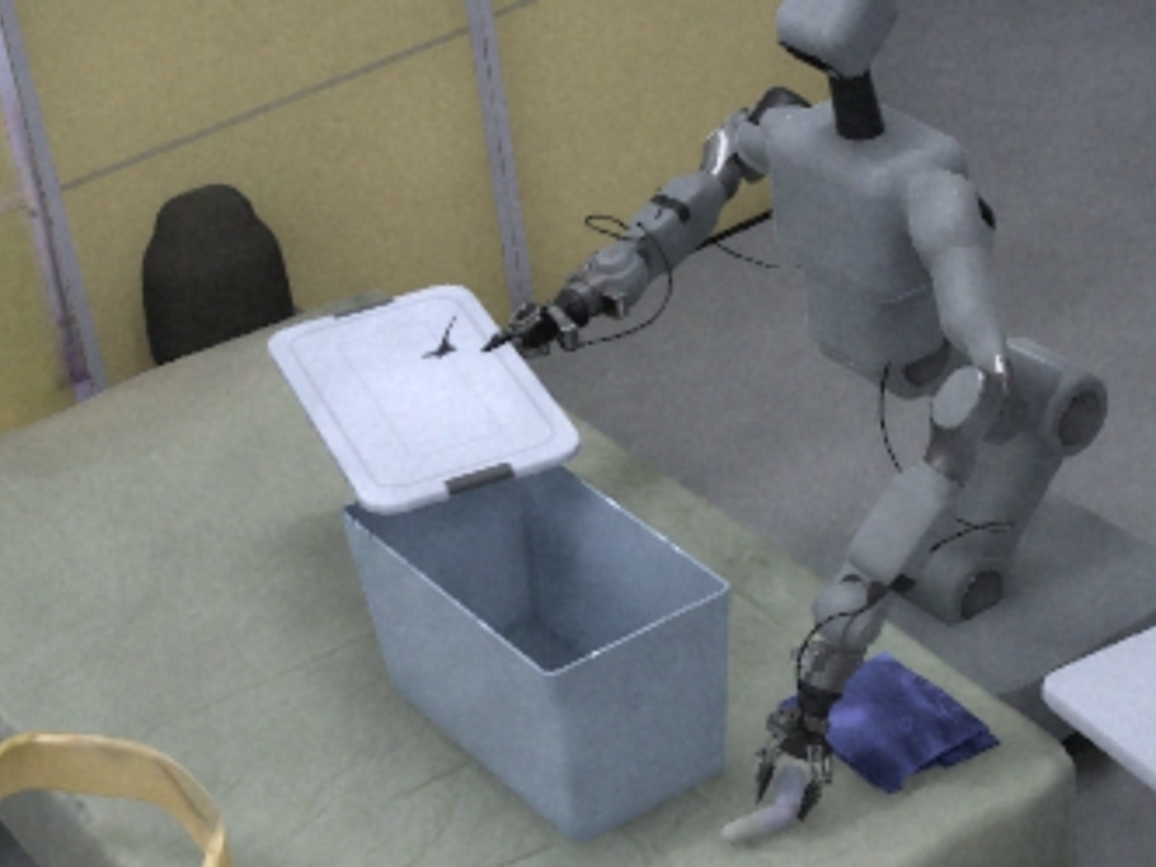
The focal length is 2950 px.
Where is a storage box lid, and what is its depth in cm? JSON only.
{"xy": [388, 433], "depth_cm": 450.3}
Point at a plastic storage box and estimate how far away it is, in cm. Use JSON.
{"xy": [611, 659], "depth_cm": 412.4}
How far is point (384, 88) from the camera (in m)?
5.963
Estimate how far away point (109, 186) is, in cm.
566.3
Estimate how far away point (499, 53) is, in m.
6.104
